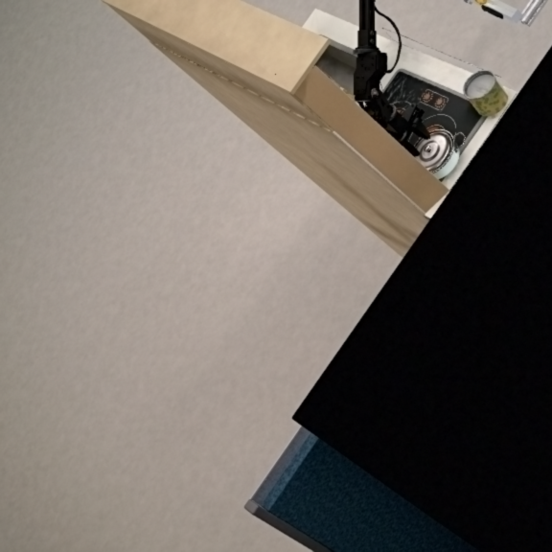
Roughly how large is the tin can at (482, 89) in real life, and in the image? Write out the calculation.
True size ≈ 8.5 cm
Endpoints: (471, 75), (500, 110)
Size in the image = √((500 − 471)² + (110 − 75)²) = 45 px
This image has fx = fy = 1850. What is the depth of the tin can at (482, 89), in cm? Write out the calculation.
Depth = focal length × true size / size in the image = 1850 × 8.5 / 45 = 349.4 cm
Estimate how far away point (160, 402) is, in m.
4.582
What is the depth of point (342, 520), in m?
3.226
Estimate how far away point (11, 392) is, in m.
4.943
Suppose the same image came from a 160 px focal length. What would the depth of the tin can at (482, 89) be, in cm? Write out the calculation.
Depth = focal length × true size / size in the image = 160 × 8.5 / 45 = 30.2 cm
